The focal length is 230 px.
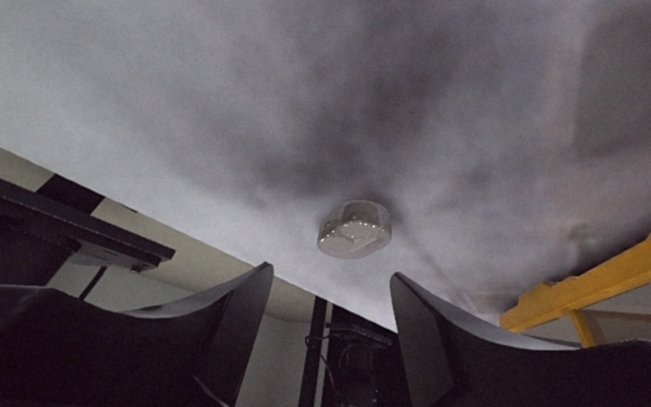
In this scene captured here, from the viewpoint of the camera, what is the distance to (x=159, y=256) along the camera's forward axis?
0.861 ft

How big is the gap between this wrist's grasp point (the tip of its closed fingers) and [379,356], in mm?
1345

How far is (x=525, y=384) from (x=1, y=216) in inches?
13.41

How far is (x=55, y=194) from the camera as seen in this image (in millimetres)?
220

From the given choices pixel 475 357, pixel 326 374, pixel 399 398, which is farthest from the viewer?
pixel 326 374

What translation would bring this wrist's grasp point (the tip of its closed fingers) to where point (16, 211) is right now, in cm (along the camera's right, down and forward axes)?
(-26.0, -3.1, 5.3)

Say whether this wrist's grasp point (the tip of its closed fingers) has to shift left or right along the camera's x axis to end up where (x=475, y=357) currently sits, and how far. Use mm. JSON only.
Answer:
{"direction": "right", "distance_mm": 38}

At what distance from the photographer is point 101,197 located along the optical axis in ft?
0.805

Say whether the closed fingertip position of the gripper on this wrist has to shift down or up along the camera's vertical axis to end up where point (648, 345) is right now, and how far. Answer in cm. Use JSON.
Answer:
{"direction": "up", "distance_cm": 1.9}

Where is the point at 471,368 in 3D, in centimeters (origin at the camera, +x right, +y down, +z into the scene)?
(4.1, 4.6, 6.4)

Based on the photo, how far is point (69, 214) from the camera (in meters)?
0.211

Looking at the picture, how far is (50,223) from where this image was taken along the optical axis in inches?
8.02

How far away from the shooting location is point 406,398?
1.043 meters

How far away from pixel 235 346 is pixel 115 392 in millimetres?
54

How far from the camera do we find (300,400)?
3.764 feet

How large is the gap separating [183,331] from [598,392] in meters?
0.086

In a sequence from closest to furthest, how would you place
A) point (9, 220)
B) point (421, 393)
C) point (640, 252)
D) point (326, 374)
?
point (421, 393) → point (640, 252) → point (9, 220) → point (326, 374)

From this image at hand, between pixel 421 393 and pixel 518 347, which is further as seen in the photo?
pixel 421 393

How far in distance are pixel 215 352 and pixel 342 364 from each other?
57.58 inches

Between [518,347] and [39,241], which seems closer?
[518,347]

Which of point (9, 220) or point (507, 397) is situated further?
point (9, 220)

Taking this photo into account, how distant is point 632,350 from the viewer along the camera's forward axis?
0.031 meters

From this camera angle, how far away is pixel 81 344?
0.124 ft

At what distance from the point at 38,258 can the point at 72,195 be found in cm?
6.4

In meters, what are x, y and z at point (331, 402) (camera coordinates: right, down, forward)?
(0.029, 1.032, 1.190)

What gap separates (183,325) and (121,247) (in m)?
0.245

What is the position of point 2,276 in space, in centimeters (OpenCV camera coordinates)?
(-25.3, 5.7, 18.0)
